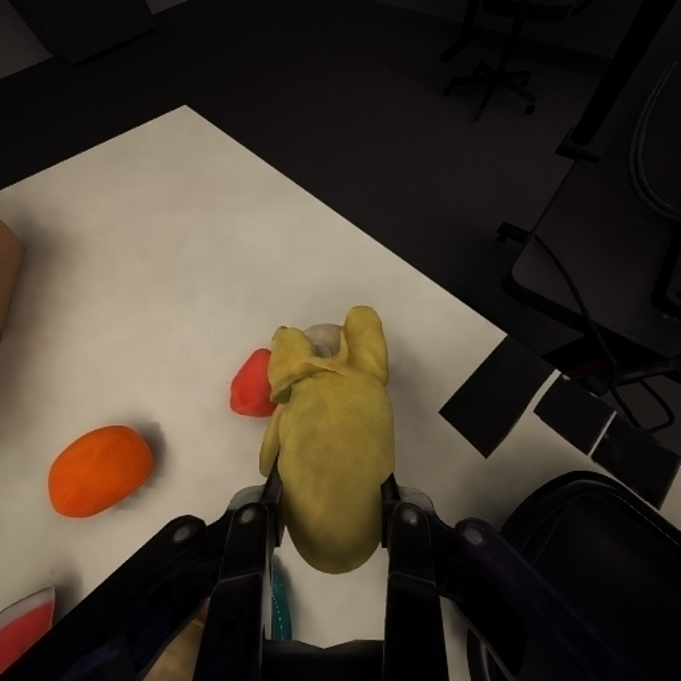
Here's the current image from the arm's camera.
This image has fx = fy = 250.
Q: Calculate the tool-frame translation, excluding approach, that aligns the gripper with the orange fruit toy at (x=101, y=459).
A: Left 15.9 cm, down 2.8 cm
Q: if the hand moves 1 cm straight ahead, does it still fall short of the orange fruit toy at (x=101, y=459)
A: Yes
